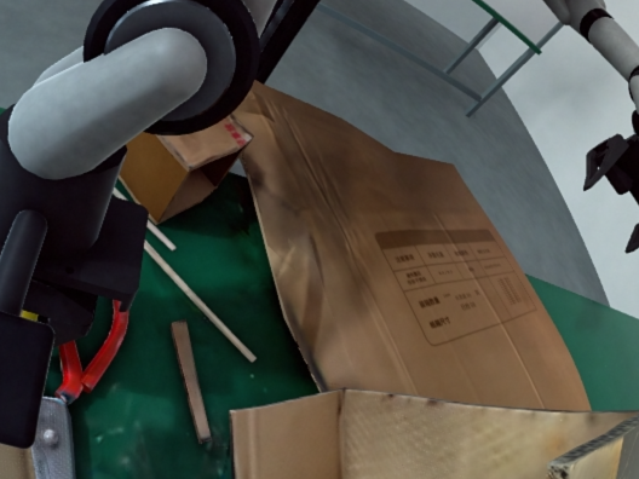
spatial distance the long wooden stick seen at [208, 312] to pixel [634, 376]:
87.2 centimetres
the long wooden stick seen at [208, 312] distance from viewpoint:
33.3 centimetres
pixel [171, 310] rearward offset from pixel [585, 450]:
21.3 centimetres
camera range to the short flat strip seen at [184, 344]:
30.8 centimetres
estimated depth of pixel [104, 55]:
12.4 centimetres
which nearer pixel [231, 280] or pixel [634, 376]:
pixel [231, 280]
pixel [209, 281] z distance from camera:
35.5 centimetres
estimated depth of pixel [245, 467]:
26.4 centimetres
